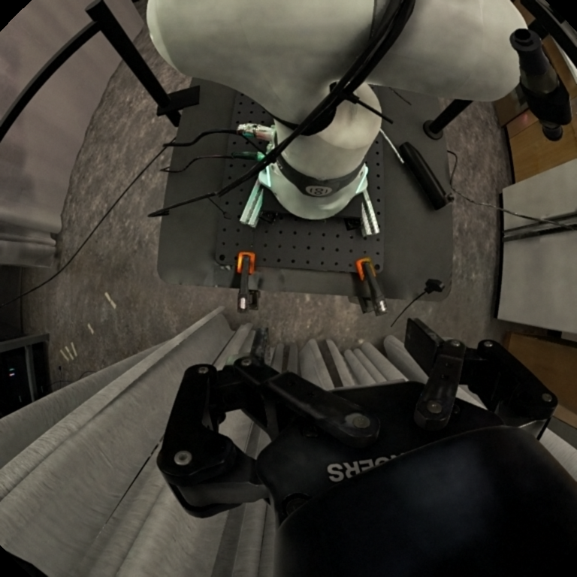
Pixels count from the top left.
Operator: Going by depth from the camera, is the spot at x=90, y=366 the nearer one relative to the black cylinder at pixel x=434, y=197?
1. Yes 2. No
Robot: 2
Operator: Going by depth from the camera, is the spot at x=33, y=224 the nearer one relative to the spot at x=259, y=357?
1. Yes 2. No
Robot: 2
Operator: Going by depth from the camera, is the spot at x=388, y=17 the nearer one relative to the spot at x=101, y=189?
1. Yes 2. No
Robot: 1
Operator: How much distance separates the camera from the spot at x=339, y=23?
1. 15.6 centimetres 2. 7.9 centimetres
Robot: 2
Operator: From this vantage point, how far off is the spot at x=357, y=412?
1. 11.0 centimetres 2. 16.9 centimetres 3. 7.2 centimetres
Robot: 3
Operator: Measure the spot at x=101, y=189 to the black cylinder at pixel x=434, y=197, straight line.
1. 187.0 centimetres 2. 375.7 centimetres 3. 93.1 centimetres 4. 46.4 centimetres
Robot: 1
